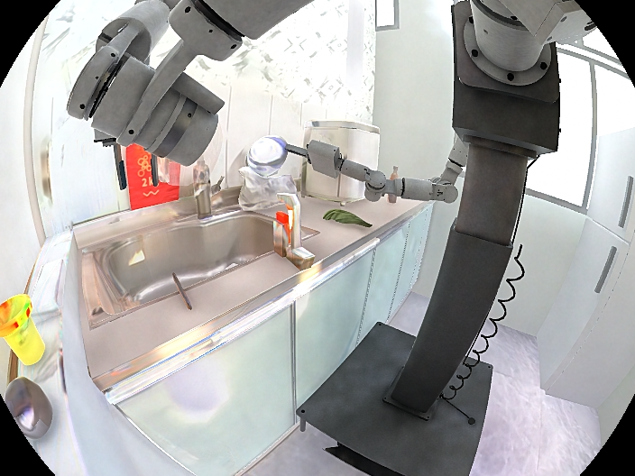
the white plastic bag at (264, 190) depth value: 31in
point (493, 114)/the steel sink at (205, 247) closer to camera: point (493, 114)
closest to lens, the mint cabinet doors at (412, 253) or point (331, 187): point (331, 187)
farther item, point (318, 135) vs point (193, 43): point (318, 135)
